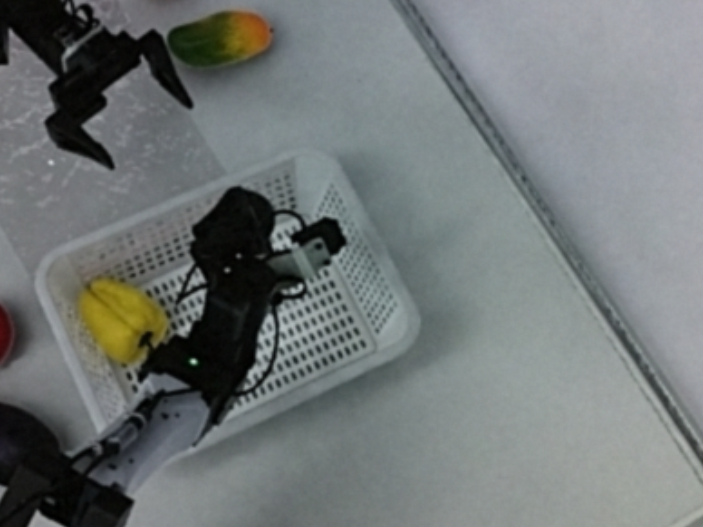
> Find which of the white plastic basket @ (53,283) and the point at (205,390) lies farther from the camera.
1: the point at (205,390)
2: the white plastic basket @ (53,283)
2
> Distance between the point at (263,76) and the point at (577,47) please
1: 0.2 meters
2: 0.5 meters
3: 0.1 meters
2
> Q: distance between the point at (20,359) and the white plastic basket @ (53,283), in metres? No need to be exact.
0.1 meters
> Distance of the yellow bell pepper @ (120,317) from the lens?
1: 0.8 meters
2: 0.4 meters
3: 1.6 meters
4: 3.0 meters
3
